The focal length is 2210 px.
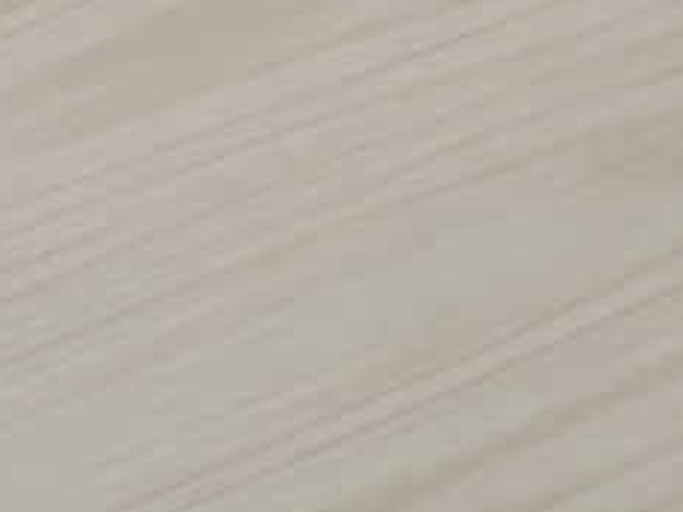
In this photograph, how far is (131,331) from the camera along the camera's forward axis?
57.2cm

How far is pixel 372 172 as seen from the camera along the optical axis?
584 millimetres

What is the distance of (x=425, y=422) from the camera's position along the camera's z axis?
1.753 ft

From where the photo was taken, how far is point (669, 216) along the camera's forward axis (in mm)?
553

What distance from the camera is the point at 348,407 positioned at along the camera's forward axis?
542 millimetres

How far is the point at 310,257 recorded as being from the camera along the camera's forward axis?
0.57m

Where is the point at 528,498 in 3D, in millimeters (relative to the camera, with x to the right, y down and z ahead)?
(43, 57, 515)

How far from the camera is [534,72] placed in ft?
1.94

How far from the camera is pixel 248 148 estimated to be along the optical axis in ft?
1.97

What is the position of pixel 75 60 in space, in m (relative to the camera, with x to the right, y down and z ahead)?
(-0.074, -0.055, 0.633)

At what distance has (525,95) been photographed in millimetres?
587
